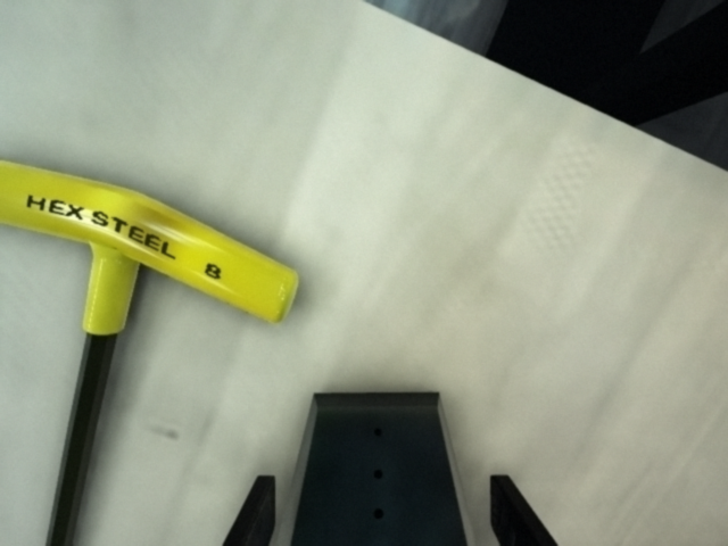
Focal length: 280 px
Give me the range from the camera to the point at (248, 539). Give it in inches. 3.4
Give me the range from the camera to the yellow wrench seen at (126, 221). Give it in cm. 9.3
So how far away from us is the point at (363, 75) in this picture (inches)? 4.1
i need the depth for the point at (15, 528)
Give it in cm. 13.4
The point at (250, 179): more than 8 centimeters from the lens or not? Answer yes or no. yes
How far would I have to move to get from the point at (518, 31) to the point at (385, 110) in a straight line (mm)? 893
